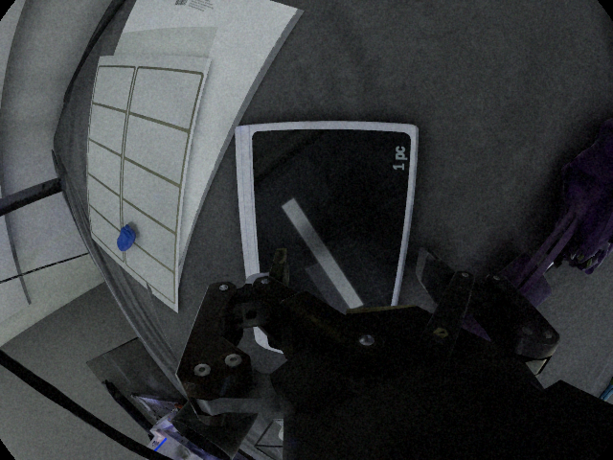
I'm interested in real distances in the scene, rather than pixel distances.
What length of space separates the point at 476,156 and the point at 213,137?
19.1 cm

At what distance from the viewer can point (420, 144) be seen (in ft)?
0.466

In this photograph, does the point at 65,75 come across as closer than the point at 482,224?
No

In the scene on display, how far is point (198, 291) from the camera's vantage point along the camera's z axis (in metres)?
0.254

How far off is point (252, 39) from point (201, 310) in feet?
0.592

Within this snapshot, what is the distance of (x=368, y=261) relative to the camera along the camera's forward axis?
0.529 feet

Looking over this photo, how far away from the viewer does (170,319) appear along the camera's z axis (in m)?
0.299

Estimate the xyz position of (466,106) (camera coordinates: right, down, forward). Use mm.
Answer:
(99, -76, 123)

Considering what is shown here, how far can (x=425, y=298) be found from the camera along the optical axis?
17.4cm

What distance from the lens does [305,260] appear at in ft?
0.578

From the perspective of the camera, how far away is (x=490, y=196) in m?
0.134

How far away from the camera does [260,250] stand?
18.6cm

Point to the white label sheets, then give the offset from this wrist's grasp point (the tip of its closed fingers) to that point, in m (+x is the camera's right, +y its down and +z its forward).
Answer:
[142,83], offset (-0.195, -0.161, 0.016)

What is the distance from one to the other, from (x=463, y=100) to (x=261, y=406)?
0.183 meters

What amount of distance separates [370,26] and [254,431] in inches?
22.25

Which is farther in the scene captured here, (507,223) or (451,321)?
(507,223)

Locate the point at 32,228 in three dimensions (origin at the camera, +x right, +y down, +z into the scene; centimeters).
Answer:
(-78.4, -0.4, 42.5)

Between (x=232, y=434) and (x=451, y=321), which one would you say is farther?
(x=232, y=434)
